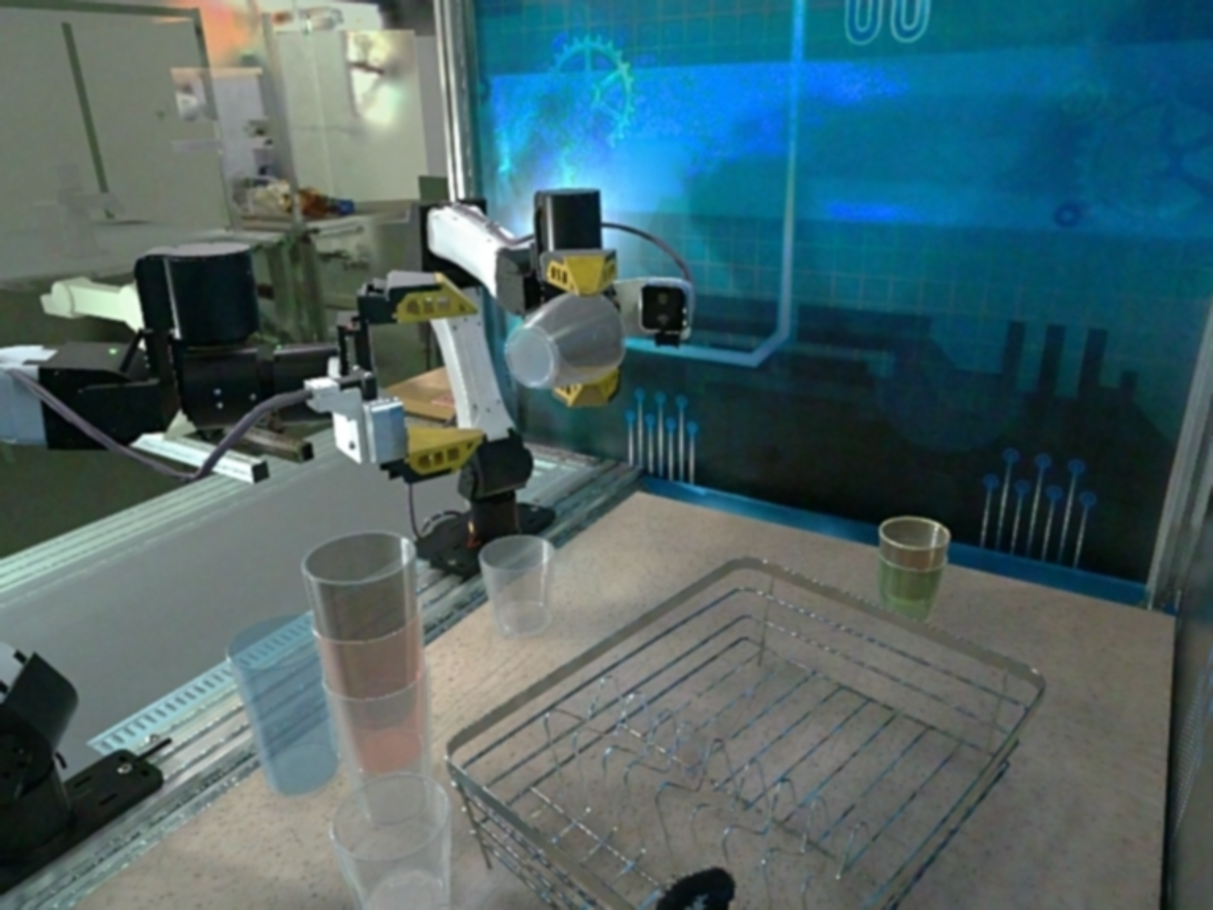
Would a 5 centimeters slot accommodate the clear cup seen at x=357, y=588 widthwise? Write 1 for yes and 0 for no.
0
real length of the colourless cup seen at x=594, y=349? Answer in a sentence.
Lengthwise, the colourless cup seen at x=594, y=349 comes in at around 9.7 centimeters.
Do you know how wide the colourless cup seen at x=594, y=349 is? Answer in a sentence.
The width across the colourless cup seen at x=594, y=349 works out to 6.8 centimeters.
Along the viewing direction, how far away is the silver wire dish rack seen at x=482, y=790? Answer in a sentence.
The distance from the camera to the silver wire dish rack seen at x=482, y=790 is 61.8 centimeters.
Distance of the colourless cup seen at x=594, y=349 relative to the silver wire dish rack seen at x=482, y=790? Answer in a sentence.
The distance of the silver wire dish rack seen at x=482, y=790 from the colourless cup seen at x=594, y=349 is about 33.0 centimeters.
